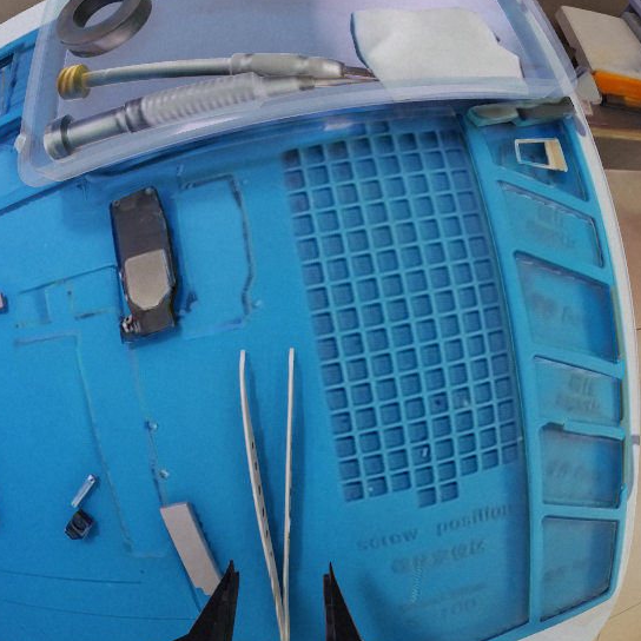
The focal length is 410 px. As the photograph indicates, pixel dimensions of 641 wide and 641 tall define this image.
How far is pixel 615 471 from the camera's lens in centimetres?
12.7

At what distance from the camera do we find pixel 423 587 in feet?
0.409

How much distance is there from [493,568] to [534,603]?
0.030m

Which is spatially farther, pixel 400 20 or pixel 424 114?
pixel 424 114

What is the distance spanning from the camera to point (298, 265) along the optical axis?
0.127m

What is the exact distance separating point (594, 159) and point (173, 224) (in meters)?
0.165

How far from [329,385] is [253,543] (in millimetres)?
62

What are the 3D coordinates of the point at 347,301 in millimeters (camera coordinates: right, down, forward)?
(8, -6, 127)

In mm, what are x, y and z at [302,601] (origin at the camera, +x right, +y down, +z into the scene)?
(-6, 103, 124)

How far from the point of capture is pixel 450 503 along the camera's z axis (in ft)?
0.412

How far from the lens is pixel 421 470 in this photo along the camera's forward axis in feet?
0.413

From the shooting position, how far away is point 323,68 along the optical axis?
106 millimetres

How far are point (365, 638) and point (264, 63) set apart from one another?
205mm

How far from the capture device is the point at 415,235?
0.128 meters

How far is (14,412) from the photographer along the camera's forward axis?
0.124m

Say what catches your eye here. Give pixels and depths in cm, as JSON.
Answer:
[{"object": "black speaker module", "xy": [151, 246], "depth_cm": 12.1}, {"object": "silver tweezers", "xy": [251, 447], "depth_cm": 11.6}, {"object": "white box", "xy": [628, 77], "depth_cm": 34.7}]
